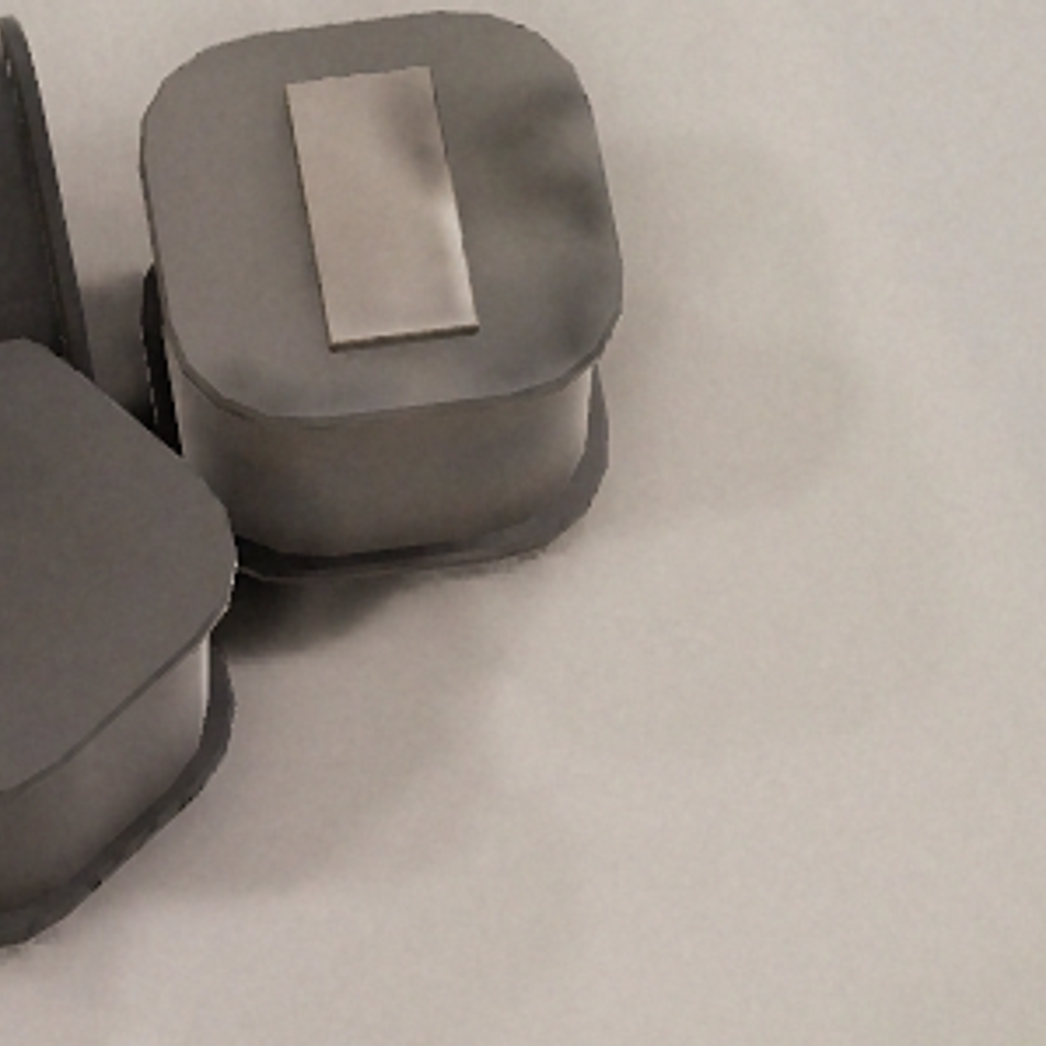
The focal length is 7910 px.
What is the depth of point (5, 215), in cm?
45.9
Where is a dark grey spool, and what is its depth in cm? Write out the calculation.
Position in the image: (376, 418)
Endpoints: (347, 21), (415, 570)
Apparent size = √((415 − 347)² + (570 − 21)²) = 553 px
Real size ≈ 3.3 cm
Depth = focal length × real size / apparent size = 7910 × 3.3 / 553 = 47.2 cm
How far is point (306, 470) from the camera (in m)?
0.464
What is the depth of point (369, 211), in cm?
46.2
